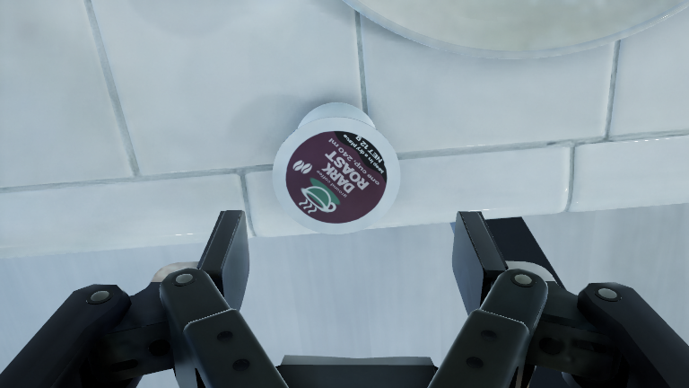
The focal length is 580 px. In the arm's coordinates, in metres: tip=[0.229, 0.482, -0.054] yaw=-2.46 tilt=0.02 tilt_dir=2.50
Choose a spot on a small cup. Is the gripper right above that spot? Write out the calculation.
Small cup: pixel (338, 175)
Spot straight below the gripper: (350, 178)
Error right in the picture ≈ -0.004 m
Error up in the picture ≈ 0.001 m
Picture right, in the arm's axes = (cos(yaw), sin(yaw)) = (cos(-2.46), sin(-2.46)) = (-0.777, -0.630)
Picture up, in the arm's axes = (-sin(yaw), cos(yaw)) = (0.630, -0.777)
Move = error right × picture right + error up × picture up = -0.004 × (-0.777, -0.630) + 0.001 × (0.630, -0.777) = (0.004, 0.002) m
Target = tip + move = (0.229, 0.482) + (0.004, 0.002) = (0.233, 0.484) m
Distance to move = √(0.004² + 0.002²) = 0.004 m
Lined up (within 0.02 m)? 0.004 < 0.02, so yes
